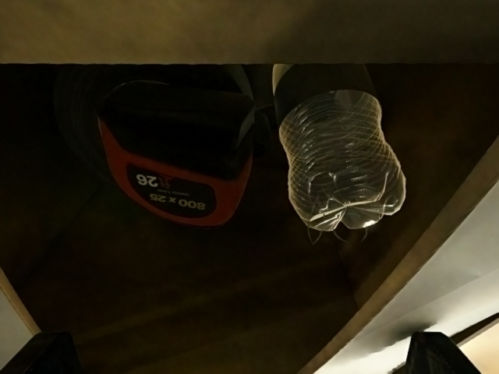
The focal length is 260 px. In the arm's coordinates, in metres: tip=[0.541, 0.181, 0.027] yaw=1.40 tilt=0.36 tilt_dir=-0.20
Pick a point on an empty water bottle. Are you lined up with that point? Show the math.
Empty water bottle: at (320, 137)
Spot straight below the gripper: (247, 166)
Gap right in the image ≈ 0.039 m
Gap up in the image ≈ 0.017 m
Image right, in the arm's axes = (cos(yaw), sin(yaw)) = (cos(1.40), sin(1.40)) = (0.170, 0.985)
Image up, in the arm's axes = (-sin(yaw), cos(yaw)) = (-0.985, 0.170)
Move = gap right × image right + gap up × image up = 0.039 × (0.170, 0.985) + 0.017 × (-0.985, 0.170) = (-0.010, 0.041) m
New position = tip + move = (0.541, 0.181) + (-0.010, 0.041) = (0.531, 0.222) m
Length of the move = √((-0.010)² + 0.041²) = 0.042 m
Lined up (within 0.02 m)? 0.042 ≥ 0.02, so no
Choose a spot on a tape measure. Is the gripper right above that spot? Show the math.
Tape measure: at (175, 167)
Spot straight below the gripper: (247, 166)
Gap right in the image ≈ -0.035 m
Gap up in the image ≈ 0.007 m
Image right, in the arm's axes = (cos(yaw), sin(yaw)) = (cos(1.40), sin(1.40)) = (0.170, 0.985)
Image up, in the arm's axes = (-sin(yaw), cos(yaw)) = (-0.985, 0.170)
Move = gap right × image right + gap up × image up = -0.035 × (0.170, 0.985) + 0.007 × (-0.985, 0.170) = (-0.013, -0.033) m
New position = tip + move = (0.541, 0.181) + (-0.013, -0.033) = (0.528, 0.148) m
Length of the move = √((-0.013)² + (-0.033)²) = 0.035 m
Lined up (within 0.02 m)? 0.035 ≥ 0.02, so no
